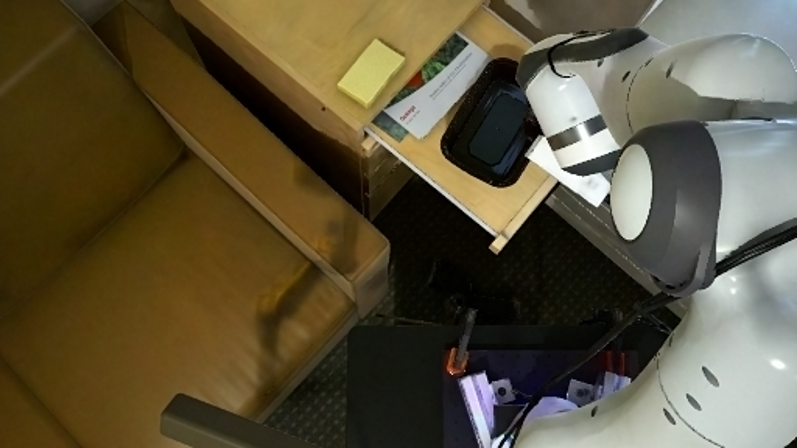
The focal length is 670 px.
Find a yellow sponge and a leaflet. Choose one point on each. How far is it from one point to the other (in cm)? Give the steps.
Yellow sponge: at (382, 69), depth ≈ 118.3 cm
Leaflet: at (396, 131), depth ≈ 122.0 cm
Difference in the image plane ≈ 10.8 cm
Depth difference = 122.0 − 118.3 = 3.7 cm
Distance = √(difference in the image plane² + depth difference²) = √(10.8² + 3.7²) = 11.4 cm
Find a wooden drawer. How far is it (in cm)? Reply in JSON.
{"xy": [369, 184], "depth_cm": 145.8}
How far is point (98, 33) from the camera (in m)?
1.26
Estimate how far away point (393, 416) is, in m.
1.06
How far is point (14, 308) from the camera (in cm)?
139.8
